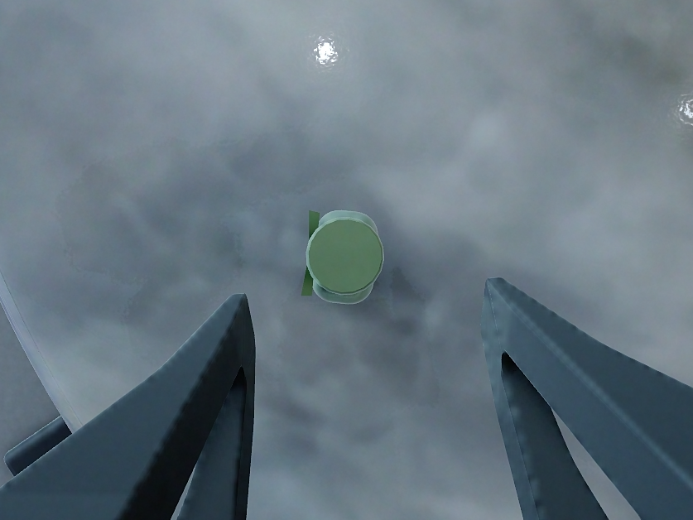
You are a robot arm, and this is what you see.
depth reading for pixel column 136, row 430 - 0.068 m
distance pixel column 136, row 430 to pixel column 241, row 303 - 0.043 m
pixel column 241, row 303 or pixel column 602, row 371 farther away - pixel column 241, row 303
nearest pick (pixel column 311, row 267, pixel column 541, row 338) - pixel column 541, row 338
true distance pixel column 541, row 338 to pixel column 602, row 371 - 0.012 m
